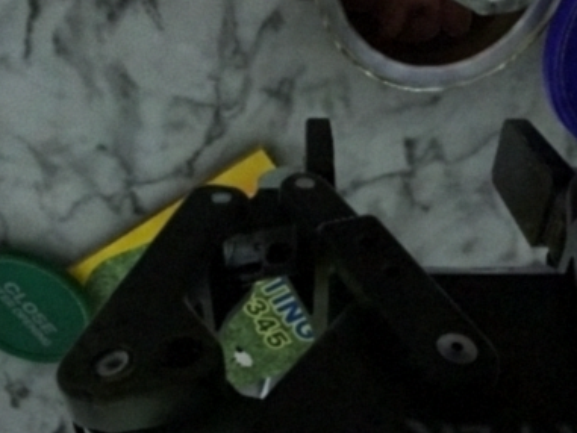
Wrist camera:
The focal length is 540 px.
How far does pixel column 208, row 47 lie from the point of view of this shot? (Unit: millimeters) Answer: By my estimate, pixel column 208, row 47 is 252 mm from the camera.
How far off is the green lid at column 9, row 302 from pixel column 220, row 190? (Unit: millimeters) Answer: The distance from pixel column 220, row 190 to the green lid at column 9, row 302 is 269 mm.
From pixel column 321, row 28, how far is pixel column 121, row 241? (Unit: millimeters) Answer: Pixel column 321, row 28 and pixel column 121, row 241 sit about 158 mm from each other.
how far apart pixel column 85, row 38 and pixel column 153, row 46
(Unit: millimeters) Answer: The estimated distance from pixel column 153, row 46 to pixel column 85, row 38 is 31 mm.
